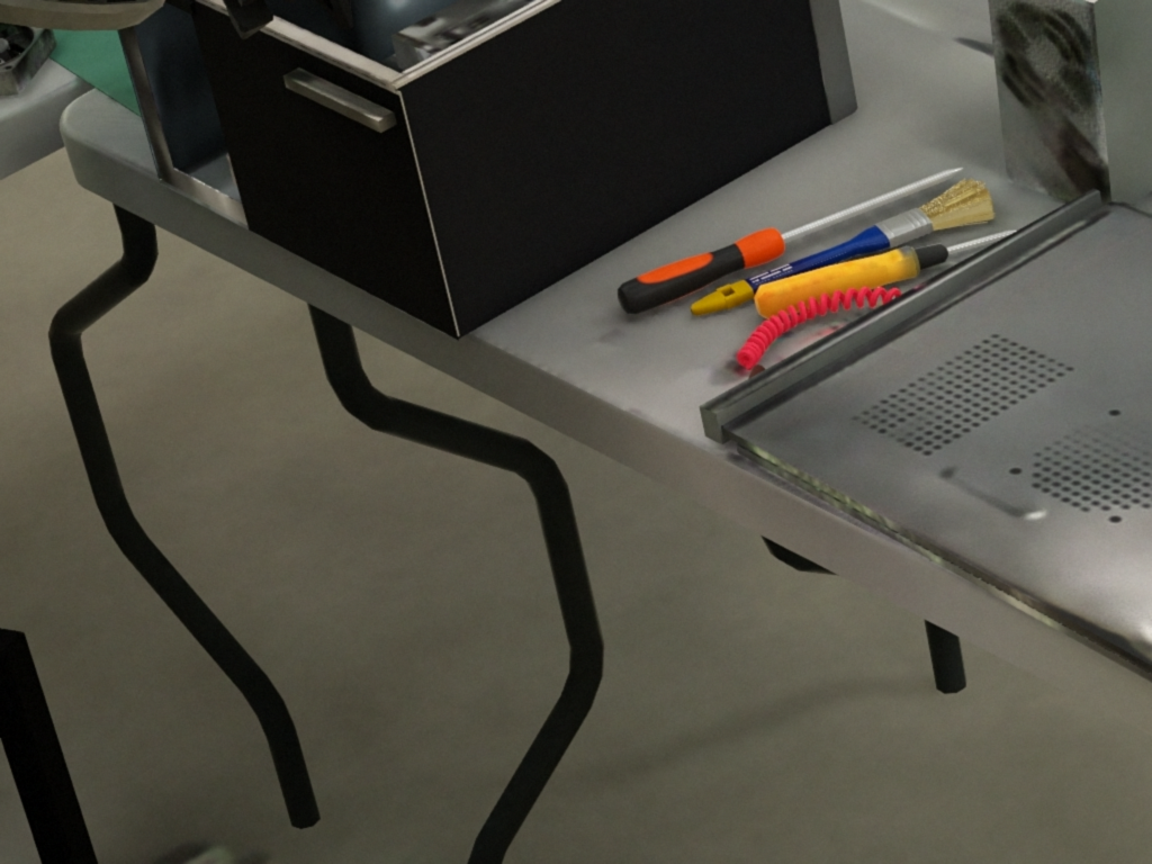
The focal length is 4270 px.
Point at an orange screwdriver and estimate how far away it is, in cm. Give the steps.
Position in the image: (740, 253)
Edge pixels: (618, 303), (958, 167)
Apparent span = √((958 - 618)² + (303 - 167)²) = 366 px
Real span ≈ 23.7 cm
Depth = focal length × real span / apparent span = 4270 × 23.7 / 366 = 276.5 cm
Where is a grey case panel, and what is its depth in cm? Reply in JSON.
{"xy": [747, 452], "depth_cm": 242.4}
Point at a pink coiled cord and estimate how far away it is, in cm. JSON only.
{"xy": [753, 353], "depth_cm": 249.4}
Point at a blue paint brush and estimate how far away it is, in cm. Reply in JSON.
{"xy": [917, 224], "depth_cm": 258.7}
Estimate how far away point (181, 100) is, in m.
2.826
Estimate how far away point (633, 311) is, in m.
2.572
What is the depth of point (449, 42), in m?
2.870
